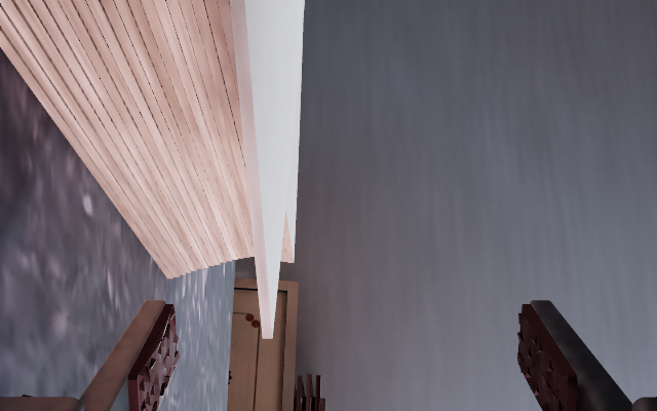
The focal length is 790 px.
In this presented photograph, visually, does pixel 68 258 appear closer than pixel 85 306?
Yes

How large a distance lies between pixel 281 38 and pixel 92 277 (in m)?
0.134

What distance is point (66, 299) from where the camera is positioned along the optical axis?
30.1cm

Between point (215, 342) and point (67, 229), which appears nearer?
point (67, 229)

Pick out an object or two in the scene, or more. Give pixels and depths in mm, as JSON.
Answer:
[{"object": "pale top panel", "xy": [259, 38], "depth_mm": 209}, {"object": "plywood sheet", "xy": [227, 65], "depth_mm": 269}]

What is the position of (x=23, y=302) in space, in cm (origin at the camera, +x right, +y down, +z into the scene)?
(-10.0, 3.2, 25.9)

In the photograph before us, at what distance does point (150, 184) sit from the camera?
1.160ft

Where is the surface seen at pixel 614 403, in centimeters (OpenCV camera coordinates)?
(5.4, 3.7, 14.9)

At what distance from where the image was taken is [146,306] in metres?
0.195

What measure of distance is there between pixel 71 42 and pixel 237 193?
0.479 feet

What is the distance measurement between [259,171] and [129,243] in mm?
196

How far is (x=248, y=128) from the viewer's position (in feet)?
0.675

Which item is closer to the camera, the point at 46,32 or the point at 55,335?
the point at 46,32

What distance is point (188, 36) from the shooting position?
25.1 centimetres

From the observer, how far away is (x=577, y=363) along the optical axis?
0.165 metres

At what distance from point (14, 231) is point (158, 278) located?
21.0 cm

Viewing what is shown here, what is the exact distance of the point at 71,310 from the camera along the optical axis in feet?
1.007

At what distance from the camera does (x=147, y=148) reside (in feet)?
1.047
